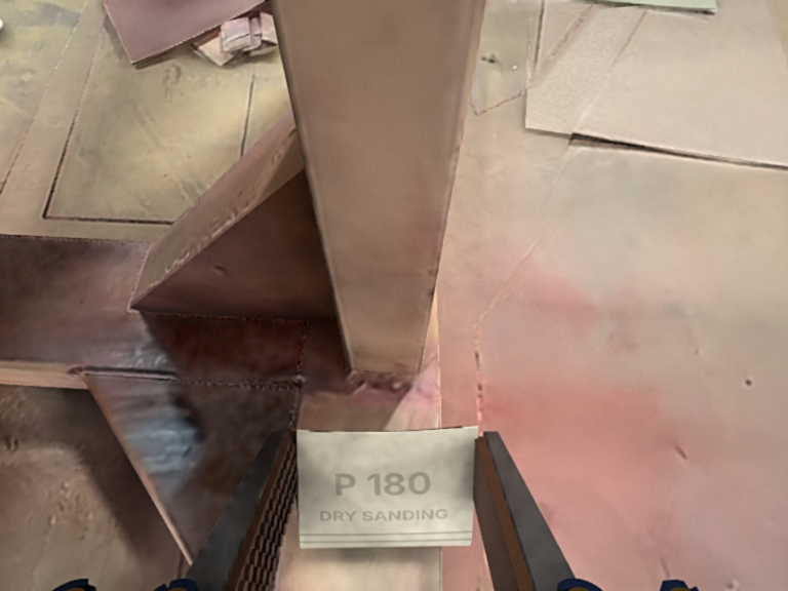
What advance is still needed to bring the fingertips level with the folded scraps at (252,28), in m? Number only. 0.253
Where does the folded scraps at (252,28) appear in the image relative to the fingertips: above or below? Above.
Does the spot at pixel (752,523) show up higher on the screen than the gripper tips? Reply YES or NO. NO.
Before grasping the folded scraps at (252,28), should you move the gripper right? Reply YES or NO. NO.
